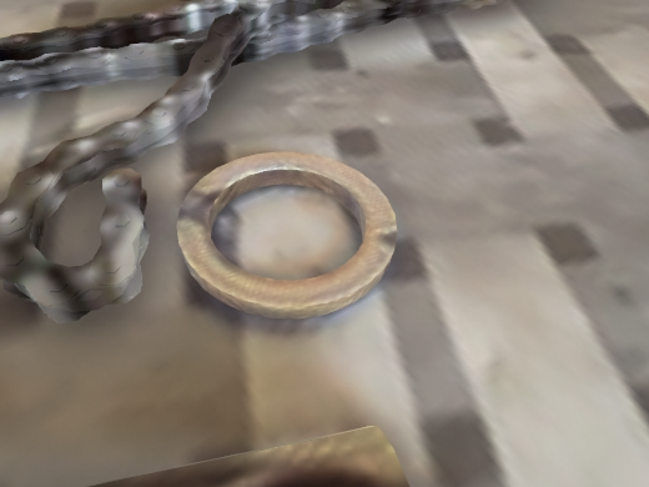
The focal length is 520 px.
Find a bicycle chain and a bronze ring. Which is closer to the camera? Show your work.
Bicycle chain: at (31, 68), depth ≈ 15.5 cm
Bronze ring: at (214, 272), depth ≈ 11.1 cm
Compare the depths: 11.1 < 15.5
Answer: bronze ring
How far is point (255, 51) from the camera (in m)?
0.173
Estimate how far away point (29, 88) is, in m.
0.158
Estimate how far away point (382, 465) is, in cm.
6.7
